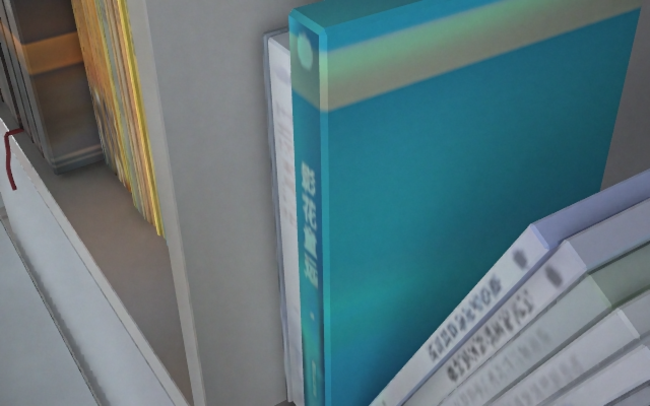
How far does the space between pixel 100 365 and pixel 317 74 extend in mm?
464

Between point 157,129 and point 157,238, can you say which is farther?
point 157,238

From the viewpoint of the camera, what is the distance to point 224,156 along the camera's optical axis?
0.334 meters

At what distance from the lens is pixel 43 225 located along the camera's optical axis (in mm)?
682

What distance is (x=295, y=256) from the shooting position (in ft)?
1.189

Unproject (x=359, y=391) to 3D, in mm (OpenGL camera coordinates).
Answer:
(16, -88, -389)

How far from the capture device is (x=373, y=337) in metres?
0.374

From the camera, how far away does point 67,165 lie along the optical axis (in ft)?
2.007

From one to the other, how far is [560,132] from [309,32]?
14.7 cm

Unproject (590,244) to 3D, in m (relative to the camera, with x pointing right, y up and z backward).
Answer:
(0.068, -0.011, -0.214)

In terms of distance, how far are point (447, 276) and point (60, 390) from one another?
450mm

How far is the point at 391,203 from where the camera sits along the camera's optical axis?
0.334m

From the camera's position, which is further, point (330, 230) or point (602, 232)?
point (330, 230)

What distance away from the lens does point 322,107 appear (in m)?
0.290

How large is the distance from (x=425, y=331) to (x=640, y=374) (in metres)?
0.197

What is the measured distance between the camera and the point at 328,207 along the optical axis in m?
0.315

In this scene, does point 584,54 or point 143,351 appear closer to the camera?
point 584,54

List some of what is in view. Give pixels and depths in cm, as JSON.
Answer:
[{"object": "shelved book", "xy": [141, 172], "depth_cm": 53.7}]
